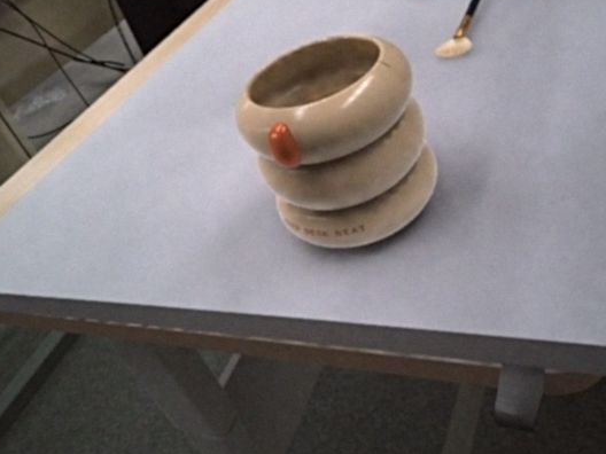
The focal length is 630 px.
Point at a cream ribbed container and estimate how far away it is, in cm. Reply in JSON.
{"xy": [360, 134], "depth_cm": 32.7}
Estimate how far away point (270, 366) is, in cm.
76.5
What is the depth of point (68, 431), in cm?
120.2
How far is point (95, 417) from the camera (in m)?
1.208
